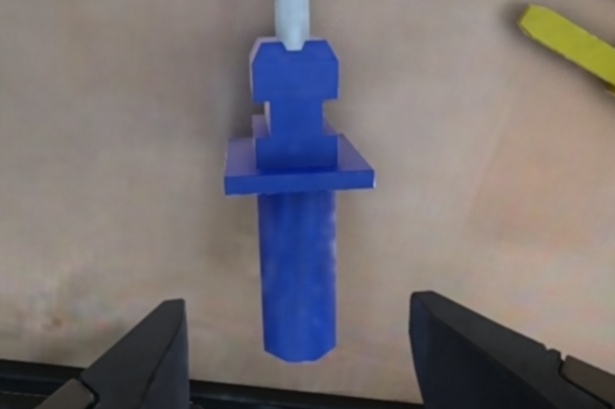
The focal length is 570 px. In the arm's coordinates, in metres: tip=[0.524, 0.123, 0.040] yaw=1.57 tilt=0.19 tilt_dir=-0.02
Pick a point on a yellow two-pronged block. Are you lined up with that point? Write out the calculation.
Yellow two-pronged block: pixel (591, 52)
Where the gripper would land: (291, 279)
Error right in the picture ≈ 0.073 m
Error up in the picture ≈ 0.038 m
Picture right, in the arm's axes = (cos(yaw), sin(yaw)) = (cos(1.57), sin(1.57)) = (0.001, 1.000)
Picture up, in the arm's axes = (-sin(yaw), cos(yaw)) = (-1.000, 0.001)
Move = error right * picture right + error up * picture up = 0.073 * (0.001, 1.000) + 0.038 * (-1.000, 0.001) = (-0.038, 0.073) m
Goal = tip + move = (0.524, 0.123) + (-0.038, 0.073) = (0.486, 0.196) m
Length of the move = sqrt((-0.038)^2 + 0.073^2) = 0.082 m
Lined up (within 0.02 m)? 0.082 >= 0.02, so no
